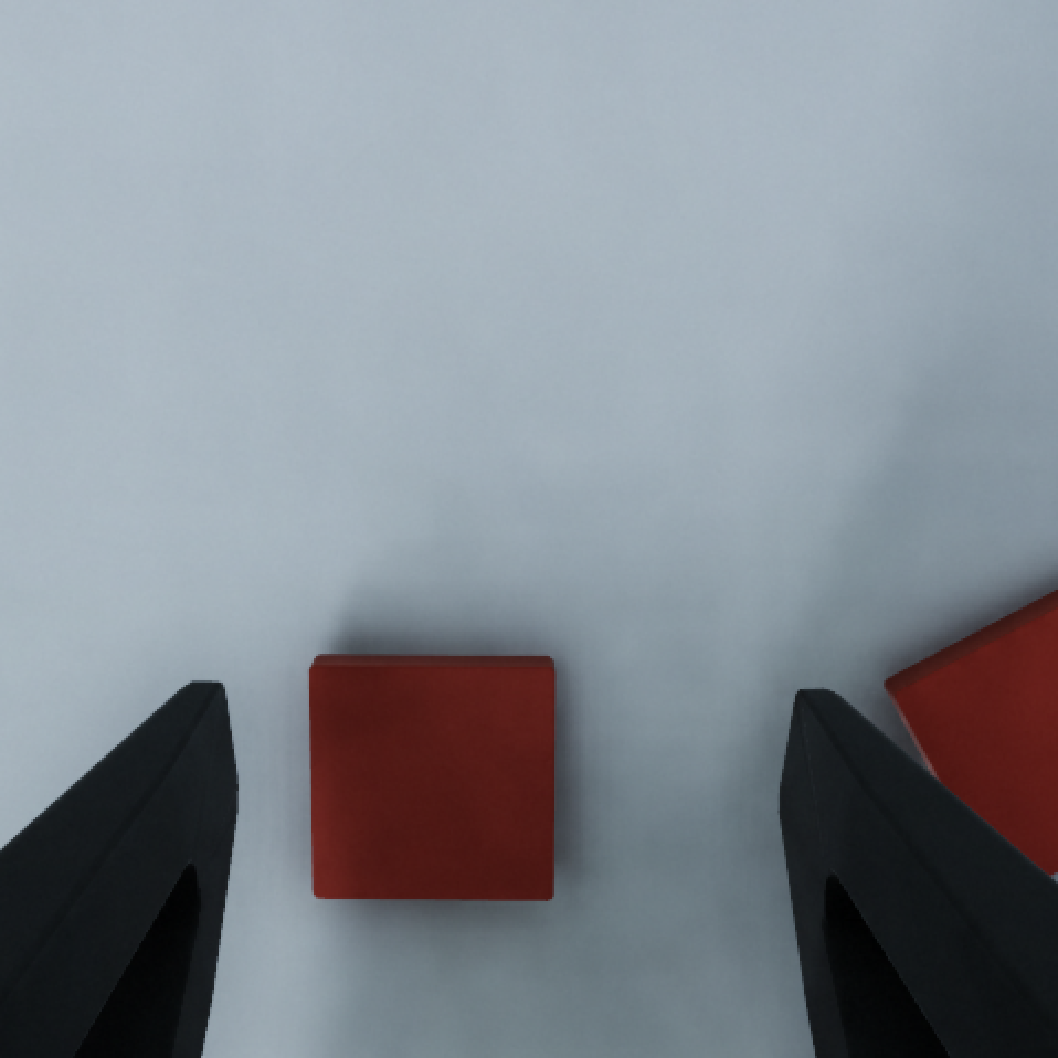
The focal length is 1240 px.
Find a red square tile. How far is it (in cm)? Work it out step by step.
Pixel: (429, 778)
Edge pixels: (311, 776), (554, 778)
Span in pixels = sqrt((554 - 311)^2 + (778 - 776)^2) = 243 px
Actual span ≈ 2.5 cm
Distance = focal length * actual span / span in pixels = 1240 * 2.5 / 243 = 12.8 cm
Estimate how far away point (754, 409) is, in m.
0.130
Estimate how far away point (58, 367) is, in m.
0.131
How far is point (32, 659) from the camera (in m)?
0.135
